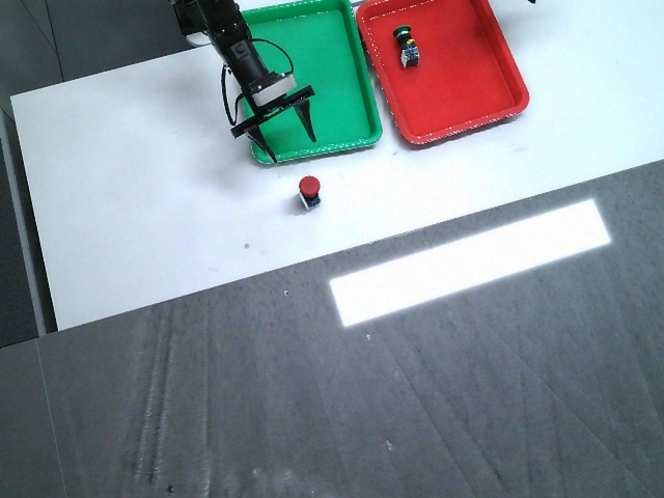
> Of pixel [644, 422] and the green button at [405, 33], which lies nearer to the camera? Answer in a sentence.
The nearer one is pixel [644, 422].
> Estimate the camera's range to the red button at [310, 190]. Tell me briefly.
Maybe 1.39 m.
> How far from the red button at [310, 190] is pixel [644, 422]? Tell me briefly.
About 0.67 m, straight-line.
> Measure the green button at [405, 33] to pixel [131, 465], straight line. Tell me briefly.
About 0.92 m.
> Distance from pixel [531, 78] to pixel [520, 206]? Tell me briefly.
Just about 0.32 m.
